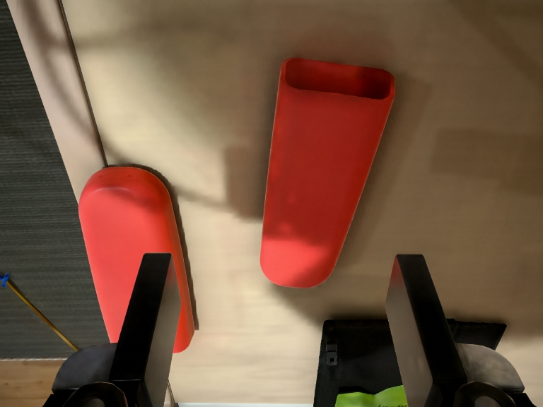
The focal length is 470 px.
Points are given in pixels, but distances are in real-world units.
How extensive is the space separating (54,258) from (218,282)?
3.688 ft

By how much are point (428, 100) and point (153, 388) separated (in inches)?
5.80

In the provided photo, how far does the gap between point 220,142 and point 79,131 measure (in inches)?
2.33

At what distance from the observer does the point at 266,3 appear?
0.167m

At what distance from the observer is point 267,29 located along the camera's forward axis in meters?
0.172

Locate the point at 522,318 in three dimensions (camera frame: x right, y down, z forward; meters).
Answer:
(0.143, 0.065, 0.267)

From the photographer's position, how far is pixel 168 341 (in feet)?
0.384

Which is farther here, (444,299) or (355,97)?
(444,299)

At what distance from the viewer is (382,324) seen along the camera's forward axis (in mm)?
265

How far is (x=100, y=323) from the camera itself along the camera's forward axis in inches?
54.94

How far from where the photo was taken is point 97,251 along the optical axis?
0.215 meters

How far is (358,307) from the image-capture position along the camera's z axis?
0.265 m

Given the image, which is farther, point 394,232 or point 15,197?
point 15,197

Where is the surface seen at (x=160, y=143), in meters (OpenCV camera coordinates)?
(-0.048, -0.026, 0.204)

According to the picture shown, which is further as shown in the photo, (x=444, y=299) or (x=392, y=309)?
(x=444, y=299)

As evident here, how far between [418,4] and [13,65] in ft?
3.125

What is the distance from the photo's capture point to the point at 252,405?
336 millimetres
